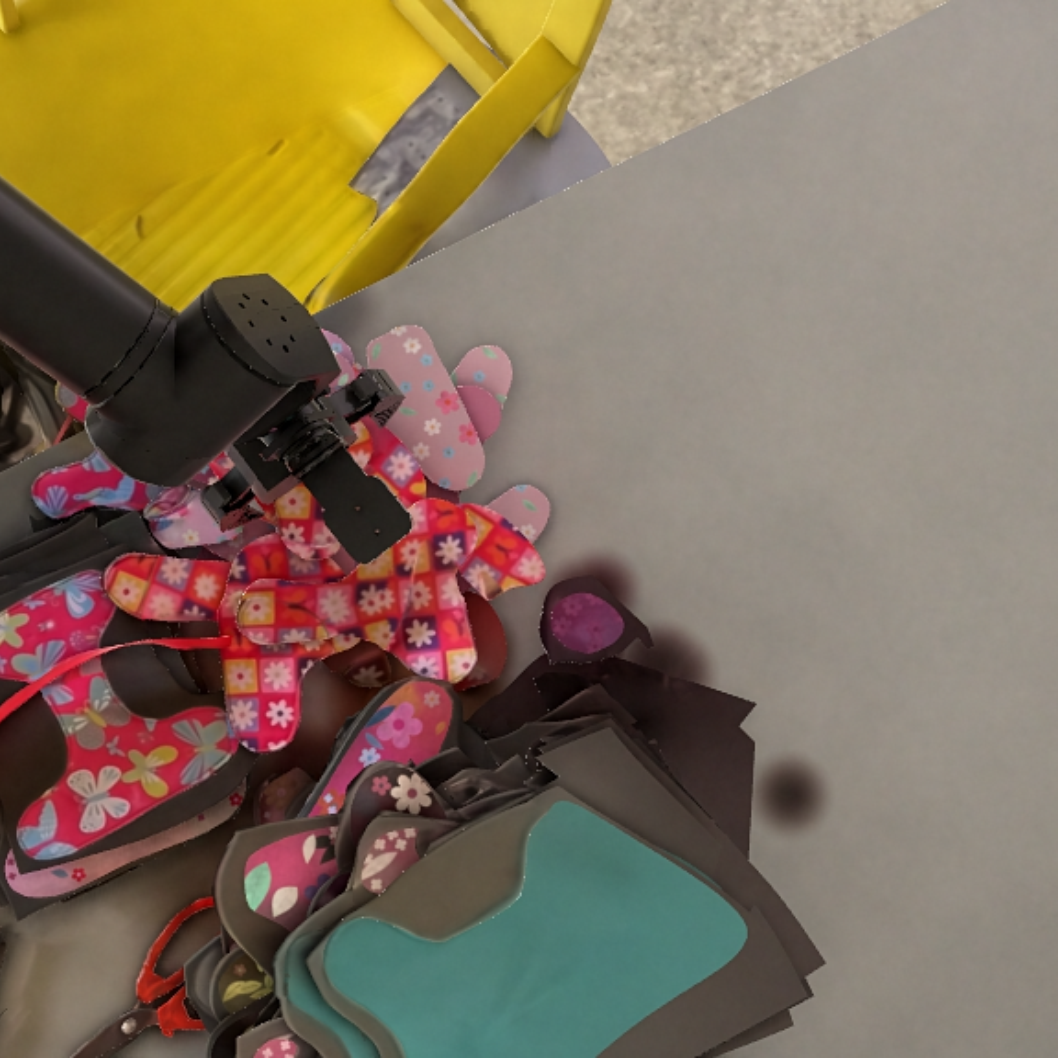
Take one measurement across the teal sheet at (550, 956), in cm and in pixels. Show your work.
Physical size: about 26.4 cm
Endpoints: (374, 1045), (707, 878)
Apparent size = sqrt((707 - 374)^2 + (1045 - 878)^2) = 373 px
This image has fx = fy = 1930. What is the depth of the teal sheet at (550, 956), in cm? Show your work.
Distance = focal length * physical size / apparent size = 1930 * 26.4 / 373 = 136.6 cm
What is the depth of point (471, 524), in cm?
150.2
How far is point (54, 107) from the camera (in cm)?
186.3
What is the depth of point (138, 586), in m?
1.49
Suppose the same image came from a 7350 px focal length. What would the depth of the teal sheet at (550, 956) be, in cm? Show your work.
Distance = focal length * physical size / apparent size = 7350 * 26.4 / 373 = 520.2 cm
